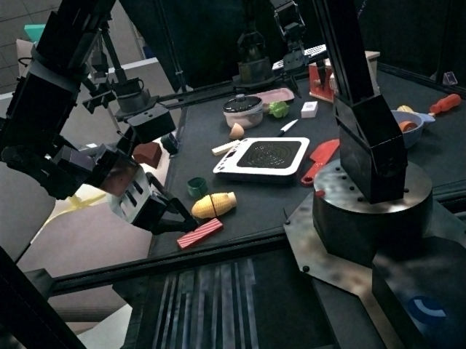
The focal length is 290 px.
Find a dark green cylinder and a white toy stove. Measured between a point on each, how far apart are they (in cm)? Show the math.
Dark green cylinder: pixel (191, 189), depth ≈ 56.9 cm
White toy stove: pixel (274, 169), depth ≈ 54.1 cm
Offset across the image ≈ 16.5 cm
Depth offset = 56.9 − 54.1 = 2.8 cm
Total distance = √(offset across the image² + depth offset²) = √(16.5² + 2.8²) = 16.7 cm
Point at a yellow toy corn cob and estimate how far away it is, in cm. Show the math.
Pixel: (225, 203)
Edge pixels: (192, 212), (235, 197)
Size in the image = √((235 − 192)² + (212 − 197)²) = 46 px
Real size ≈ 7.9 cm
Depth = focal length × real size ÷ size in the image = 290 × 7.9 ÷ 46 = 49.8 cm
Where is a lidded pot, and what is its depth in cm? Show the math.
Pixel: (255, 115)
Edge pixels: (227, 121), (262, 114)
Size in the image = √((262 − 227)² + (121 − 114)²) = 36 px
Real size ≈ 10.2 cm
Depth = focal length × real size ÷ size in the image = 290 × 10.2 ÷ 36 = 82.2 cm
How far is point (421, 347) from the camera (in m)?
0.216
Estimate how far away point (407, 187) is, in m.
0.308
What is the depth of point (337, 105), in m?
0.308
